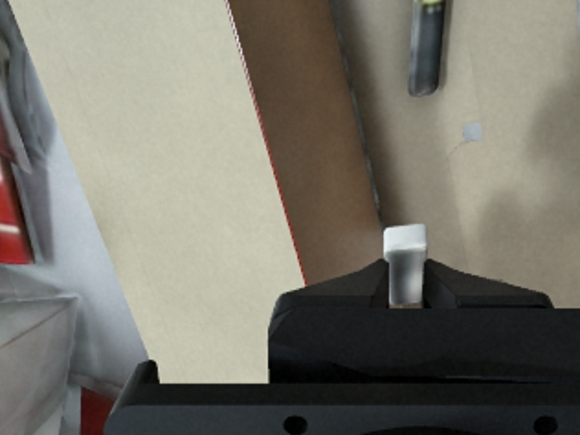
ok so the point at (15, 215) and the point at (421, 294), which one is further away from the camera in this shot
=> point at (15, 215)
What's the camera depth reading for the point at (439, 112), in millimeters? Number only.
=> 300
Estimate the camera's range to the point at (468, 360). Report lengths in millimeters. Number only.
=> 128
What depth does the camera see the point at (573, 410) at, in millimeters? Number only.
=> 113
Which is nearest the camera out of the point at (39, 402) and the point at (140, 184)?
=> point at (140, 184)
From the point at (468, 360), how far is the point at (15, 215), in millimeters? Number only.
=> 305
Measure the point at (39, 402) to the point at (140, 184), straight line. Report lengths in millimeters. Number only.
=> 181
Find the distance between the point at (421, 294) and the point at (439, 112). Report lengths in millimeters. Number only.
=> 108
